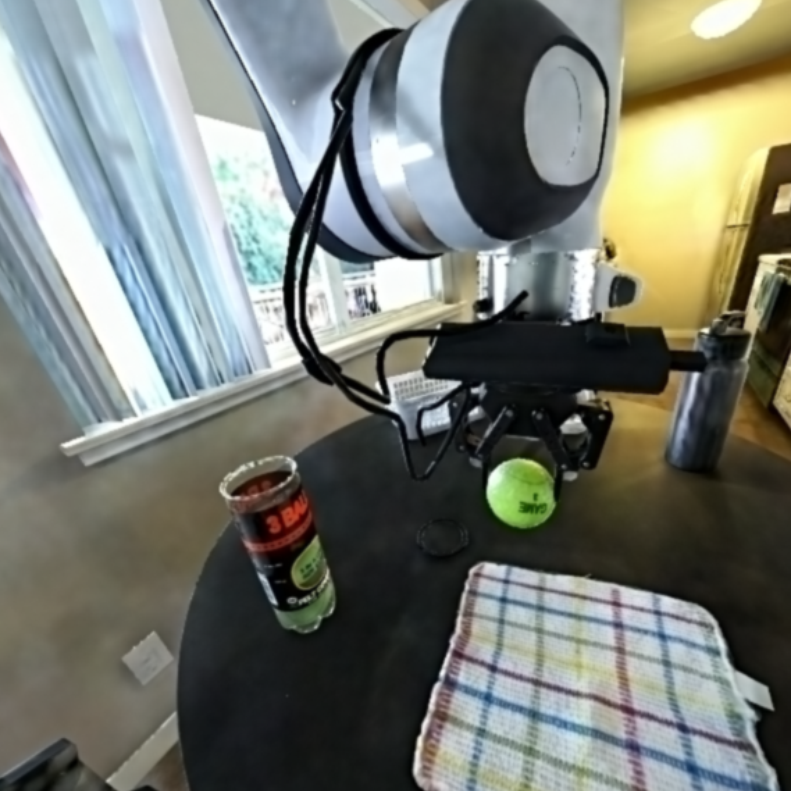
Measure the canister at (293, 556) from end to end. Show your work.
True size ~ 20.9 cm
Opposite edges: (251, 462), (321, 618)
Apparent size = sqrt((321 - 251)**2 + (618 - 462)**2) = 171 px
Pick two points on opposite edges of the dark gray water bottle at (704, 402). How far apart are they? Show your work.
True size ~ 21.1 cm
Opposite edges: (684, 471), (718, 360)
Apparent size = sqrt((718 - 684)**2 + (471 - 360)**2) = 116 px
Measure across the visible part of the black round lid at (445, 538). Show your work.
True size ~ 8.2 cm
Opposite edges: (417, 538), (468, 538)
Apparent size = 468 - 417 = 51 px
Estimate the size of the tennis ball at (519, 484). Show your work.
True size ~ 6.7 cm
Opposite edges: (516, 458), (524, 528)
Apparent size = sqrt((524 - 516)**2 + (528 - 458)**2) = 70 px
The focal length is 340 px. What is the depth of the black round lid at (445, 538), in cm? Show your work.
Distance from the camera = focal length * true size / apparent size = 340 * 8.2 / 51 = 54.7 cm
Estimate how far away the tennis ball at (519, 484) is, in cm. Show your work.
Distance from the camera = focal length * true size / apparent size = 340 * 6.7 / 70 = 32.5 cm
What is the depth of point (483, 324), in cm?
20.4
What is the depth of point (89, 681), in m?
0.780
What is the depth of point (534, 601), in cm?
43.4
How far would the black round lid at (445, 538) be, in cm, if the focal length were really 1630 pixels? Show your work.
Distance from the camera = focal length * true size / apparent size = 1630 * 8.2 / 51 = 262.1 cm
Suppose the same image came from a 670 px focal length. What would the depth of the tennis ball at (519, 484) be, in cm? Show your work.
Distance from the camera = focal length * true size / apparent size = 670 * 6.7 / 70 = 64.1 cm
